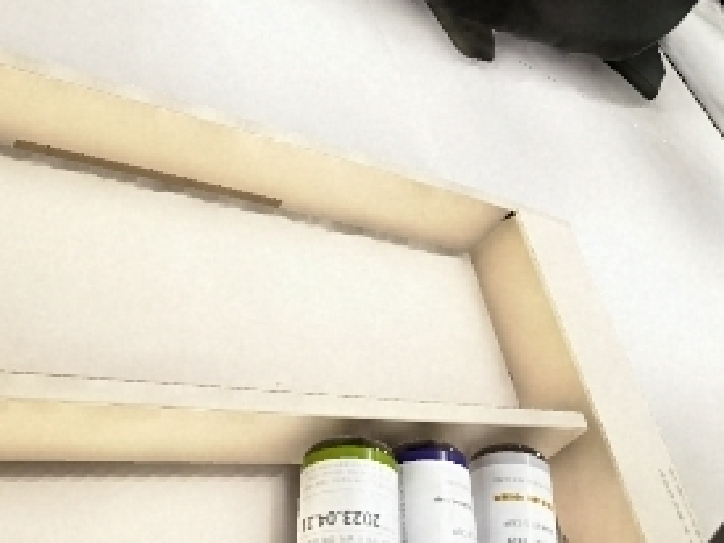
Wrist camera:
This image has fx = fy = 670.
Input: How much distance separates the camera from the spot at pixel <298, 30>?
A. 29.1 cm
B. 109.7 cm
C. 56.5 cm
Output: A
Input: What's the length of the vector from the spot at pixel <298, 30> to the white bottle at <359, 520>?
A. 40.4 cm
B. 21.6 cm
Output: B
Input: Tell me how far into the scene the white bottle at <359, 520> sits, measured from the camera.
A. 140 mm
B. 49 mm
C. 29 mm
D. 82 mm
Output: A
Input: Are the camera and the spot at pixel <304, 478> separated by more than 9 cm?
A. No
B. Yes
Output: B
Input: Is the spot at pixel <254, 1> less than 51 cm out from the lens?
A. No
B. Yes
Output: B
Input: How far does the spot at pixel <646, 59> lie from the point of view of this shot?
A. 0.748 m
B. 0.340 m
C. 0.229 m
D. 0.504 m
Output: D
